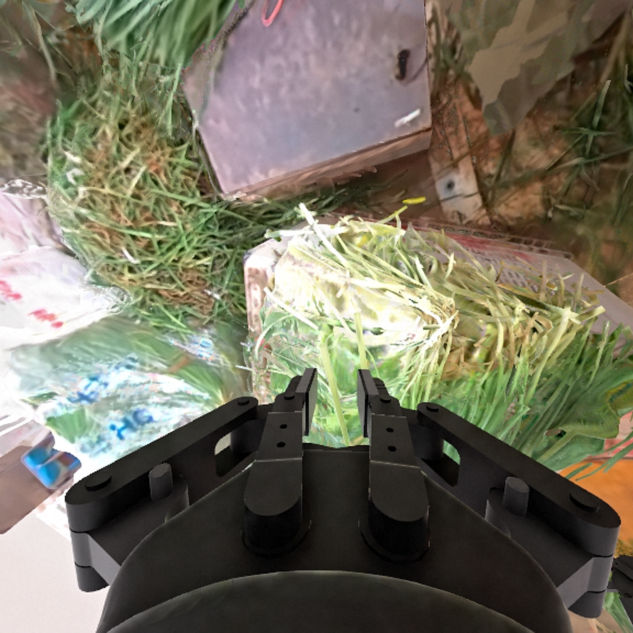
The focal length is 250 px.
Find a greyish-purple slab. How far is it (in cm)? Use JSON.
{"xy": [287, 96], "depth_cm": 36.5}
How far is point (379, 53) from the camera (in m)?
0.314
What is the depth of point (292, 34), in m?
0.331
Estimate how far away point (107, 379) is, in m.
0.618
